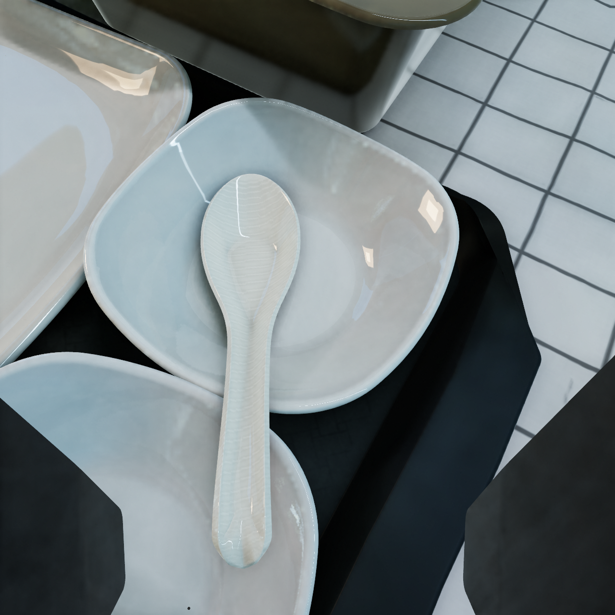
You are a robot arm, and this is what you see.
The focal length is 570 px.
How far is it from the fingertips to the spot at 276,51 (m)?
about 0.223 metres
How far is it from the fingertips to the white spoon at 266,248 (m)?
about 0.170 metres
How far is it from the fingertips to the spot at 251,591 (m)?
about 0.104 metres
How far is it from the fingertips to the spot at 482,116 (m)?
about 0.270 metres
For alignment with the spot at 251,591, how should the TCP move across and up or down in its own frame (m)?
left: 0.015 metres, down: 0.063 metres
